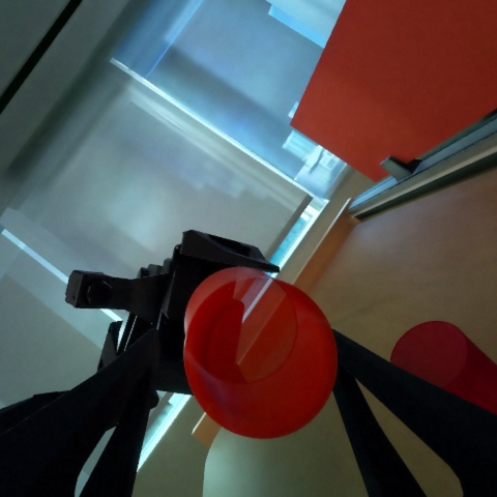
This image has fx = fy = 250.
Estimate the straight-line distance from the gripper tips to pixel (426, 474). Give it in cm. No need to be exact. roughly 31 centimetres
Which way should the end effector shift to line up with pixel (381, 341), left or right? Hmm, right.
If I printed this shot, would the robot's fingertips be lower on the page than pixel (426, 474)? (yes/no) No.
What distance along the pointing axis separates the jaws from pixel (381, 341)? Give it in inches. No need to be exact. Roughly 9 inches.
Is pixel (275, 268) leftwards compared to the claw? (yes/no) no
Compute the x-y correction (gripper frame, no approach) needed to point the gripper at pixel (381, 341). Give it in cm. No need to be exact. You'd move 27 centimetres right and 23 centimetres down.
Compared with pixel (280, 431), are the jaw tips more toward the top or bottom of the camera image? The jaw tips are closer to the top edge than pixel (280, 431).
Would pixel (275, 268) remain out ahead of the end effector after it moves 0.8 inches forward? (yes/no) yes
